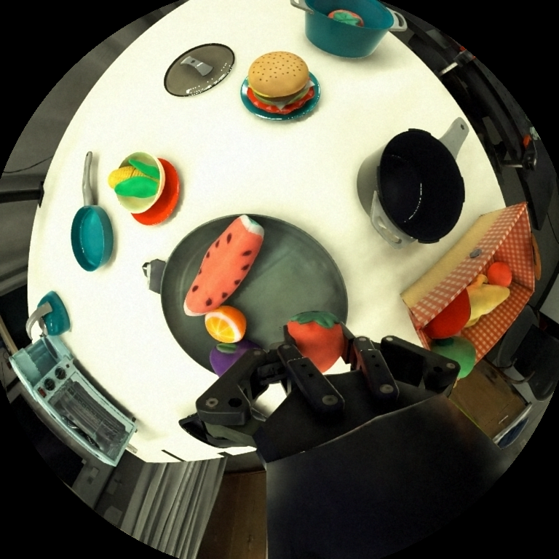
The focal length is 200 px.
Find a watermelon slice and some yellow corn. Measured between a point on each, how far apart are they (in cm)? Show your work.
Watermelon slice: at (234, 247), depth ≈ 19.7 cm
Yellow corn: at (138, 180), depth ≈ 18.1 cm
Gap in the image plane ≈ 14.9 cm
Depth gap = 19.7 - 18.1 = 1.6 cm
Total distance = √(gap in the image plane² + depth gap²) = √(14.9² + 1.6²) = 15.0 cm
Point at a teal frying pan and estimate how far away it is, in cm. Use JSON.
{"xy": [97, 235], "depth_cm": 25.2}
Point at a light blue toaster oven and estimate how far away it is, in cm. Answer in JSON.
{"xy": [105, 423], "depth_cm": 33.5}
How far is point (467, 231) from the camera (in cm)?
22.5
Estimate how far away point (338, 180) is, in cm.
22.4
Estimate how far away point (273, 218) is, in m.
0.207
